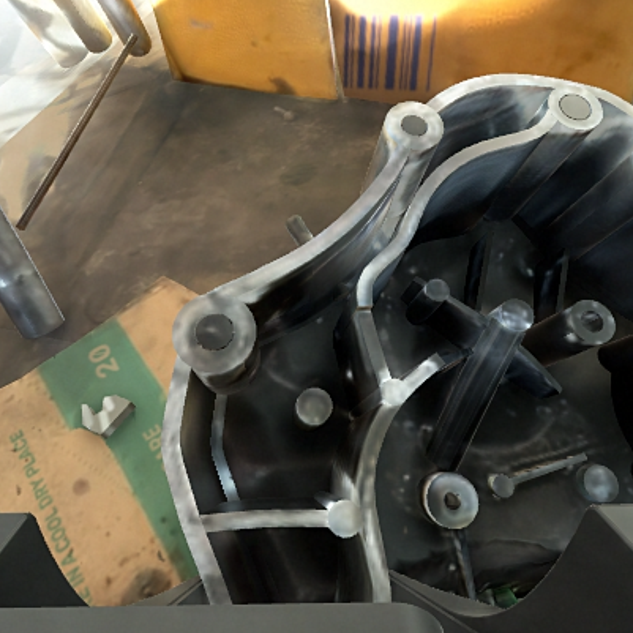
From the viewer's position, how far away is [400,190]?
194 millimetres

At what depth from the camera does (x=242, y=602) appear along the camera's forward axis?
13.0 centimetres

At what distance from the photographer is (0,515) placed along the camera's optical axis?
45 millimetres

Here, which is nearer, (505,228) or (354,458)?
(354,458)

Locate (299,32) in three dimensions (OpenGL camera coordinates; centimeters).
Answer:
(-2.3, 36.1, -58.5)

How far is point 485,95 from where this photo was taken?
188 millimetres

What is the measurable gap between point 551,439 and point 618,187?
0.110 metres

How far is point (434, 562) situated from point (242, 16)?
66.1 centimetres

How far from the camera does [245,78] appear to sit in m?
0.675

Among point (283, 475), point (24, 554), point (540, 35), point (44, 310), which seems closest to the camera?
point (24, 554)

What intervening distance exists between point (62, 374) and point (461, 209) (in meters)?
0.291

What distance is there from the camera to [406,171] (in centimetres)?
18.2

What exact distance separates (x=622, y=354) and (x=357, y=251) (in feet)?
0.434

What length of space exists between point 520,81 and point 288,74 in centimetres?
52.8

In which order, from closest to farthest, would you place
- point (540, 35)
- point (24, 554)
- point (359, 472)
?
1. point (24, 554)
2. point (359, 472)
3. point (540, 35)

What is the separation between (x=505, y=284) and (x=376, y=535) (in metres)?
0.165

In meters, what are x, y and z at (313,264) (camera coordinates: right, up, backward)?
(-0.001, 0.018, -0.158)

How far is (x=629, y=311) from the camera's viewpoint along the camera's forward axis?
0.792ft

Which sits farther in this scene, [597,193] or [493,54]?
[493,54]

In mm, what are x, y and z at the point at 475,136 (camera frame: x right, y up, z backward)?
(72, 81, -211)

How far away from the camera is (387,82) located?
23.10 inches

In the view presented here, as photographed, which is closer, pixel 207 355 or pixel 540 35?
pixel 207 355

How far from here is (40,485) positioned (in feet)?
0.950
